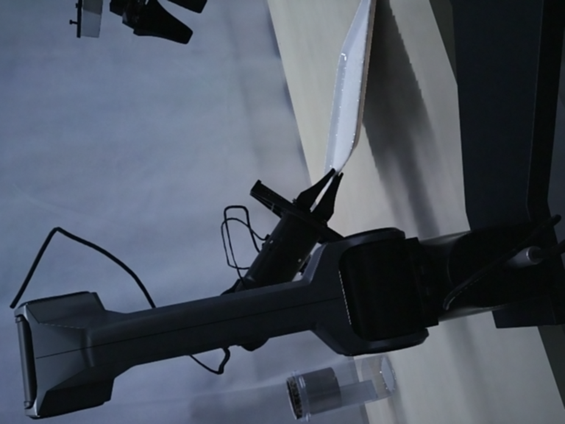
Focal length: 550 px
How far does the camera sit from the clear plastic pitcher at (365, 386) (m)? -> Approximately 0.916 m
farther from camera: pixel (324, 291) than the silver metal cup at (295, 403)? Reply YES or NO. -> NO
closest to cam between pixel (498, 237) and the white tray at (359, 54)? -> Pixel (498, 237)
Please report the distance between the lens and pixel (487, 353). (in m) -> Approximately 0.617 m
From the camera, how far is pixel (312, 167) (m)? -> Approximately 1.243 m
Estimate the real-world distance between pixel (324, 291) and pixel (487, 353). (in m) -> Approximately 0.286 m
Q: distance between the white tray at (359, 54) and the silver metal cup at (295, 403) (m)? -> Approximately 0.560 m
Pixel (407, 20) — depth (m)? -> Approximately 0.670 m
